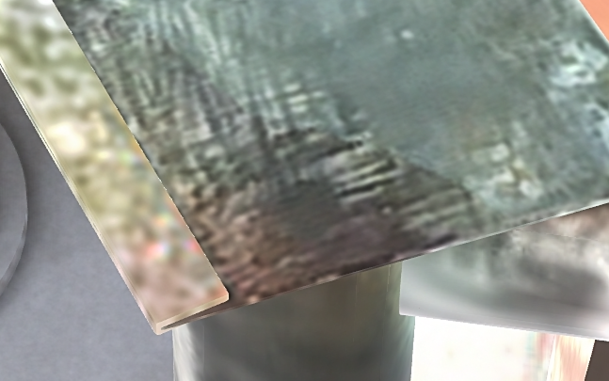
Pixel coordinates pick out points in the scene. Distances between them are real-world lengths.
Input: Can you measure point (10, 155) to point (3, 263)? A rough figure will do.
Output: 3 inches.
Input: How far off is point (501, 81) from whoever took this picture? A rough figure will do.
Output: 20 inches.
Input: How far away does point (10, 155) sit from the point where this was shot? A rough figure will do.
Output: 64 inches.
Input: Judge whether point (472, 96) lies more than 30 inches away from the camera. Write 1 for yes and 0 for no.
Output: 0
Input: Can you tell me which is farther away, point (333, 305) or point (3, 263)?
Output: Point (3, 263).
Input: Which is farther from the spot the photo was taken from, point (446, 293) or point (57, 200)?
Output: Point (57, 200).
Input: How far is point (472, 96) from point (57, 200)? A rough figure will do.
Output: 45 inches.
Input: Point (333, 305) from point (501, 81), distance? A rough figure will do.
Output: 2 inches.
